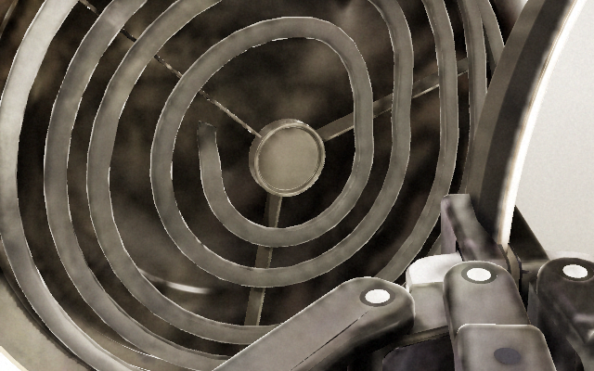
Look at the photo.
**Question:** Check whether the spot at pixel (547, 275) lies at a greater depth than the spot at pixel (143, 180).
(1) Yes (2) No
**Answer:** 2

**Question:** What's the camera depth reading for the spot at pixel (481, 287)?
(1) 118 mm (2) 435 mm (3) 226 mm (4) 837 mm
**Answer:** 1

**Question:** Quick one: depth of the spot at pixel (6, 215)?
(1) 212 mm (2) 117 mm
**Answer:** 1

**Question:** Is the spot at pixel (500, 104) farther from the camera than the spot at pixel (581, 339), or is it the other way around?
(1) the spot at pixel (500, 104) (2) the spot at pixel (581, 339)
**Answer:** 1

**Question:** How far away from the viewer does the spot at pixel (65, 278) sit?
(1) 257 mm (2) 367 mm
**Answer:** 1

**Question:** If I drew a straight line from the spot at pixel (581, 339) to the spot at pixel (143, 180), how long would it be?
(1) 105 mm (2) 53 mm (3) 208 mm (4) 27 mm
**Answer:** 3

